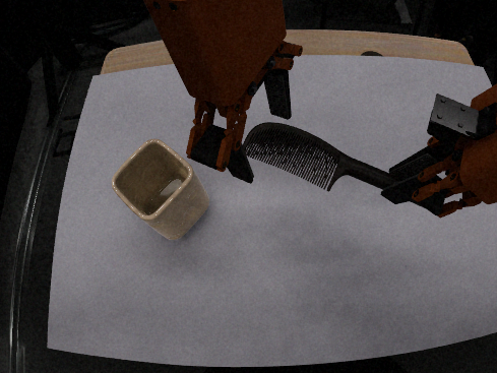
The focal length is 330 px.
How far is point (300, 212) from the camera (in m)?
0.45
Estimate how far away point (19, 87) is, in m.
1.11
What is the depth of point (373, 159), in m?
0.47
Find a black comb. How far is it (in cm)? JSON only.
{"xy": [264, 137], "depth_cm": 35.1}
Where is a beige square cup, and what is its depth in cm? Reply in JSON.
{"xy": [148, 187], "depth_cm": 43.3}
